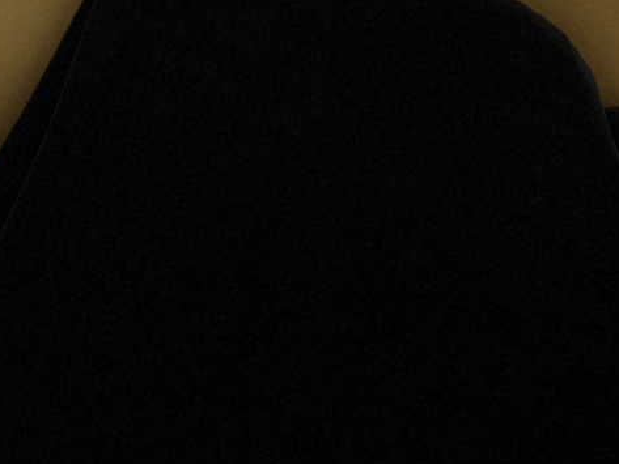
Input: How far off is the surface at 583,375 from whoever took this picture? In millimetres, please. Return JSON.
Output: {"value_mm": 76}
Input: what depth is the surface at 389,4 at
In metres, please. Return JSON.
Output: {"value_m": 0.085}
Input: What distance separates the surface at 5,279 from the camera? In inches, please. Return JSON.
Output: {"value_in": 3.8}
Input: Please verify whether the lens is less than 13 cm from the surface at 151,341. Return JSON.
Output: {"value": true}
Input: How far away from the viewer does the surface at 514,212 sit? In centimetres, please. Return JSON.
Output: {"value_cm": 7.9}
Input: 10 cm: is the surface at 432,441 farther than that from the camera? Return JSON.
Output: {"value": false}
